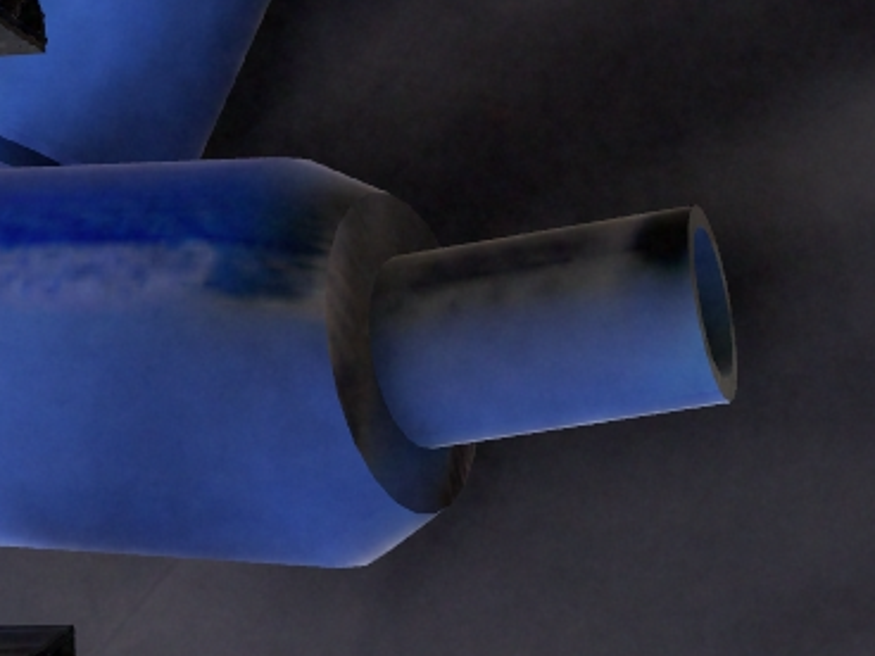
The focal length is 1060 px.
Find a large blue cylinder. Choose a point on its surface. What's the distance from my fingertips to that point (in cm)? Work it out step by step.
Where the fingertips would meet: at (30, 343), depth ≈ 18.7 cm
Large blue cylinder: at (305, 329), depth ≈ 14.5 cm
Ahead = object depth - fingertip depth = 14.5 - 18.7 = -4.2 cm
Right of the fingertips ≈ 5.5 cm
Down from the fingertips ≈ -0.1 cm
Distance = √(ahead² + right² + down²) = √((-4.2)² + 5.5² + (-0.1)²) = 6.9 cm
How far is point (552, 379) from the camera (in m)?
0.145
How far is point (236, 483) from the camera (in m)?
0.148
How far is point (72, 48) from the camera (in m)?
0.209
